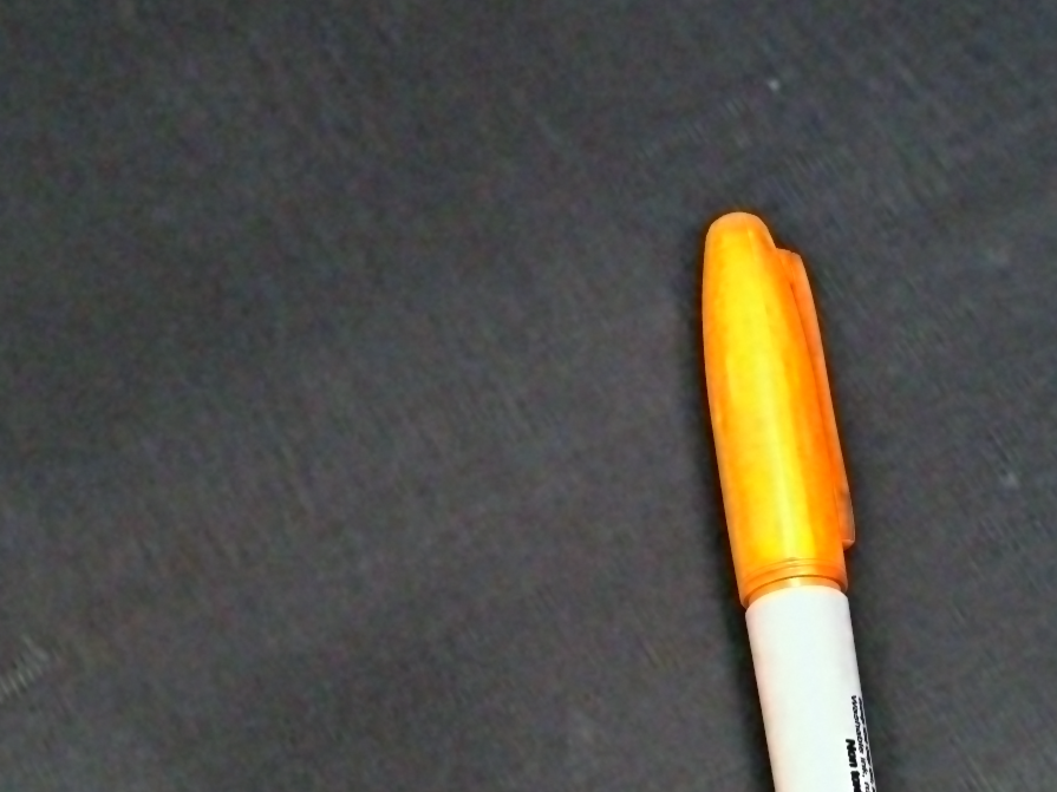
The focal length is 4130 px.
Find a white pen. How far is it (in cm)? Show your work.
Position in the image: (813, 745)
Edge pixels: (766, 735), (865, 720)
Apparent size = sqrt((865 - 766)**2 + (735 - 720)**2) = 100 px
Real size ~ 1.2 cm
Distance = focal length * real size / apparent size = 4130 * 1.2 / 100 = 49.6 cm
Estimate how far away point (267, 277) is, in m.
0.53
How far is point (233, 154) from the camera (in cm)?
53.5
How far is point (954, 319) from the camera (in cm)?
51.9
